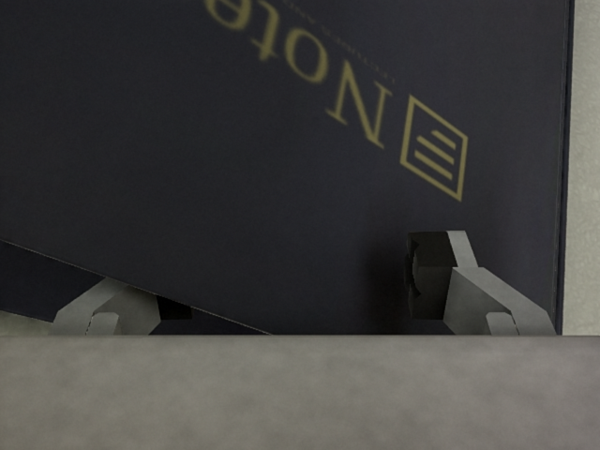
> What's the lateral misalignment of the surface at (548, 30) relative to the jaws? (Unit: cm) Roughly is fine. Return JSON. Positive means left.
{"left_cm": -11}
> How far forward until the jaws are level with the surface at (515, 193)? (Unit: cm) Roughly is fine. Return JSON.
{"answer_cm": 7}
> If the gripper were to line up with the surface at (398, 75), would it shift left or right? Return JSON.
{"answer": "right"}
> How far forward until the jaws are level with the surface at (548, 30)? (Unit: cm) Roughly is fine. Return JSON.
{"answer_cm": 15}
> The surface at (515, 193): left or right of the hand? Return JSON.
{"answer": "right"}
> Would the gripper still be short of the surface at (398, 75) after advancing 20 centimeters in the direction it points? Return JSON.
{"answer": false}
